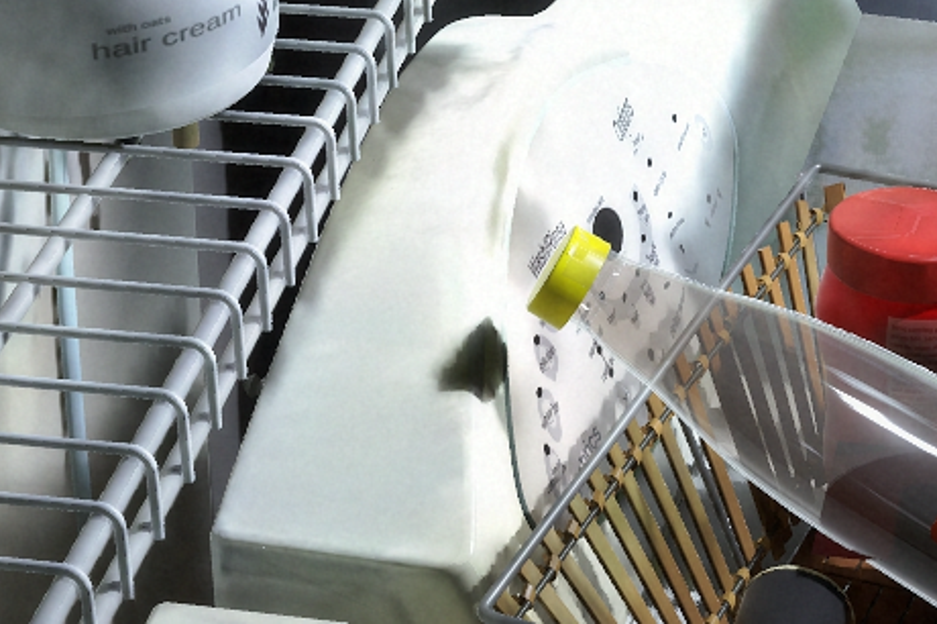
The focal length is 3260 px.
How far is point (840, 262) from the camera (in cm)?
120.2
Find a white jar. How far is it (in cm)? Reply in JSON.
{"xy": [21, 31], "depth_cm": 88.6}
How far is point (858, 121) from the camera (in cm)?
160.8
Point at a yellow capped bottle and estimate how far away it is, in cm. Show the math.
Pixel: (915, 514)
Opposite edges: (762, 489), (840, 328)
Span in pixels = sqrt((840 - 762)**2 + (489 - 328)**2) = 179 px
Real span ~ 6.6 cm
Depth = focal length * real span / span in pixels = 3260 * 6.6 / 179 = 120.2 cm
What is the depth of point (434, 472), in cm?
115.4
